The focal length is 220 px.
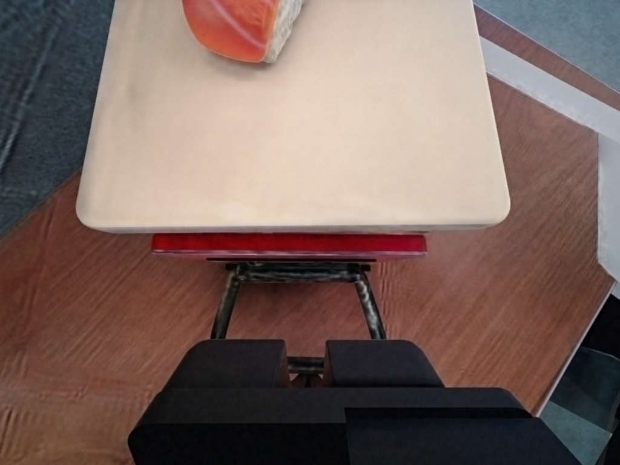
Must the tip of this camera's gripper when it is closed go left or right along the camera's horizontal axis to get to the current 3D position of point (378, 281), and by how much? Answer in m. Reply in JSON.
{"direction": "right", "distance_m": 0.053}

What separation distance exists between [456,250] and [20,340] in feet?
1.09

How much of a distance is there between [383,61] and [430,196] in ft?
0.18

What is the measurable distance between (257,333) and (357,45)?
0.572 ft

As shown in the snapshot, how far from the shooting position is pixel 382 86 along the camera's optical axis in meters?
0.08

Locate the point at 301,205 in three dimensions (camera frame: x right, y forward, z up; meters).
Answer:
(-0.003, 0.071, 0.009)

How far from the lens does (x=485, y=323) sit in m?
0.16

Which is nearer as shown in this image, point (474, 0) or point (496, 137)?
point (496, 137)

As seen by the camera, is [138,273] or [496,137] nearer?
[496,137]

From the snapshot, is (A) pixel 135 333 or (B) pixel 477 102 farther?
(A) pixel 135 333

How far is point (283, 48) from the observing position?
0.08m

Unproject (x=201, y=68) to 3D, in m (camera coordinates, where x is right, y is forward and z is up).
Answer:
(-0.041, 0.081, 0.061)

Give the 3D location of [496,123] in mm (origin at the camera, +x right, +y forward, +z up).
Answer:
(166, 193, 97)

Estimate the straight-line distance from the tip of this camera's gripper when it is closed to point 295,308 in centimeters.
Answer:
4.3

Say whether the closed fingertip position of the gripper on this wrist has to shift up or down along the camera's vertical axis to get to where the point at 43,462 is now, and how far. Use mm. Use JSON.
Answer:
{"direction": "down", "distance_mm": 61}

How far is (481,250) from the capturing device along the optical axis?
17.2cm

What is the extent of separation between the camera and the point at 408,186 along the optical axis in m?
0.07

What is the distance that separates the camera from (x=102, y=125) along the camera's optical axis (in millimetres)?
76

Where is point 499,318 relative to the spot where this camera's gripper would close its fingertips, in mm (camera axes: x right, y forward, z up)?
(143, 23, 27)

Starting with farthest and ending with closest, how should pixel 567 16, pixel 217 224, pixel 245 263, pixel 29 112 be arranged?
1. pixel 567 16
2. pixel 29 112
3. pixel 245 263
4. pixel 217 224

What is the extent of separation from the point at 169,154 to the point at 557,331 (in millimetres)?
268

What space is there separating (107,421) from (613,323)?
64.9cm

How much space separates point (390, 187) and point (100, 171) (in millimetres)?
98

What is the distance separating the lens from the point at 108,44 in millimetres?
83

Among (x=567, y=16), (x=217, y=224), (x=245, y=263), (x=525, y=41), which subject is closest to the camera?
(x=217, y=224)

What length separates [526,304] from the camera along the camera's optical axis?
16.4 centimetres

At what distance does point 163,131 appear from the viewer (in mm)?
76
